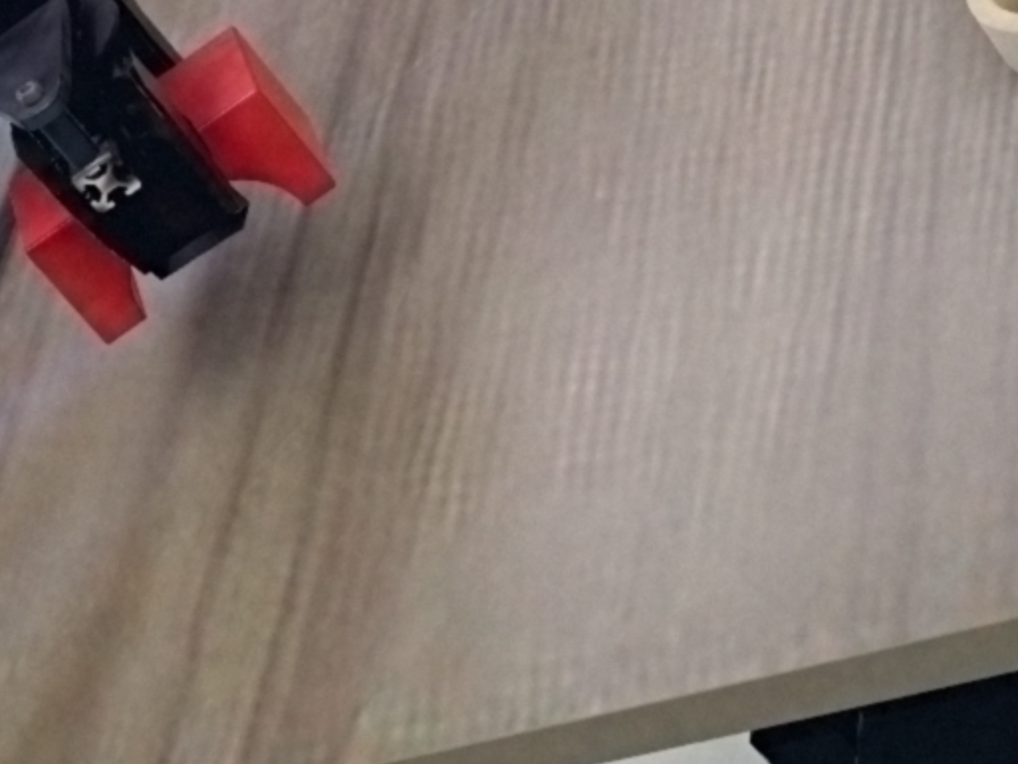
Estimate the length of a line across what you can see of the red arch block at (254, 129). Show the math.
Real size ≈ 4.1 cm
Endpoints: (198, 49), (308, 204)
Size in pixels = sqrt((308 - 198)^2 + (204 - 49)^2) = 190 px
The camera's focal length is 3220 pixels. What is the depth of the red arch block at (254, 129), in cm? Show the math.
Depth = focal length * real size / size in pixels = 3220 * 4.1 / 190 = 69.5 cm
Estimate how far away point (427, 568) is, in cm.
61.9
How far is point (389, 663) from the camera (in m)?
0.606
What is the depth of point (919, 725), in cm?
54.9
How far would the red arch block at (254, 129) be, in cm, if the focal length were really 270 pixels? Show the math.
Depth = focal length * real size / size in pixels = 270 * 4.1 / 190 = 5.8 cm
